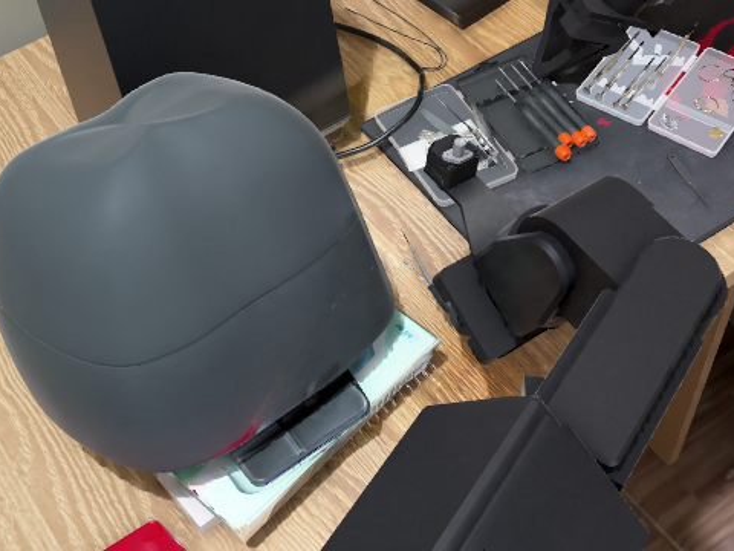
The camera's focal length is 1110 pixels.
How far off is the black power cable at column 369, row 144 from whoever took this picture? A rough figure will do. ~93 cm
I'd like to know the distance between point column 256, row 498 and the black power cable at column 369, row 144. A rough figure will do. ~34 cm
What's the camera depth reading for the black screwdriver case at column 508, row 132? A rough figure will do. ~96 cm
